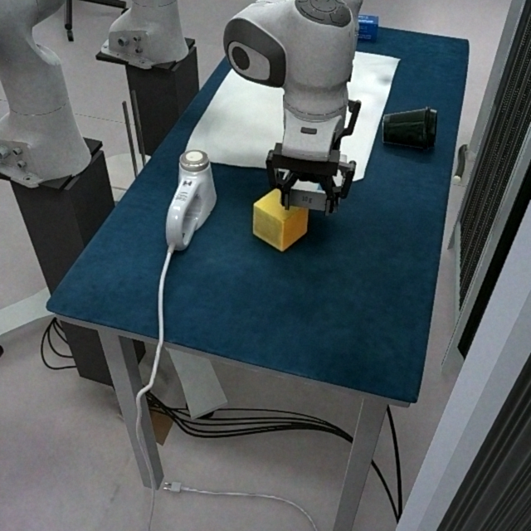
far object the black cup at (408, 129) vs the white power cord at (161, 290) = The black cup.
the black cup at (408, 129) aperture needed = 3.3 inches.
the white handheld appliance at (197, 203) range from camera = 44.3 inches.
